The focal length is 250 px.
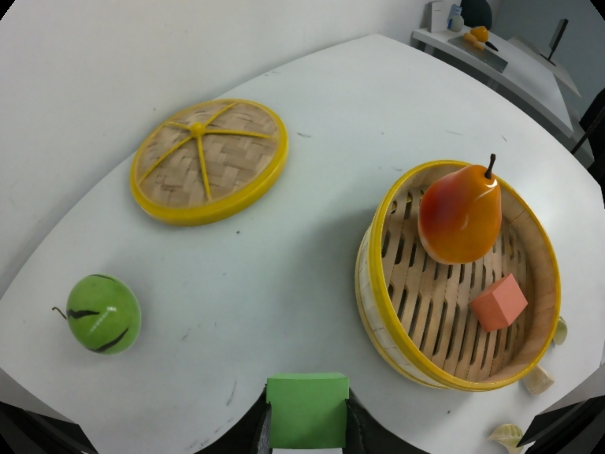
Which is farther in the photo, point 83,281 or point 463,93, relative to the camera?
point 463,93

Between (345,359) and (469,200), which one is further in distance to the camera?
(345,359)

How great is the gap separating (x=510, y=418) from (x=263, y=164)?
0.403 meters

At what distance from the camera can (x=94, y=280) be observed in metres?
0.158

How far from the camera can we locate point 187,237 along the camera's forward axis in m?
0.252

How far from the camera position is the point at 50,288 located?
21.1cm

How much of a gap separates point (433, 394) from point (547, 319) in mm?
137

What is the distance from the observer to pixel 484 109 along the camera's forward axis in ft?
1.305

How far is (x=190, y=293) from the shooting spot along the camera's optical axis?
0.730 feet

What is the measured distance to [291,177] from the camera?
0.952ft

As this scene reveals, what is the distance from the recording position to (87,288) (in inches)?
5.82

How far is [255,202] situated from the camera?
10.76 inches

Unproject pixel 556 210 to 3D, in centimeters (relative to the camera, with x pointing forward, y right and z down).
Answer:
(27.8, 44.0, -2.9)

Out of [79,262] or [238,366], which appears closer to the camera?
[238,366]

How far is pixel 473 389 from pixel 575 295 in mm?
299

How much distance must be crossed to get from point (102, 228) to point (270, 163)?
0.236m

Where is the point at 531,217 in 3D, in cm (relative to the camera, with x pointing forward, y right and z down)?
(19.9, 25.4, -1.0)
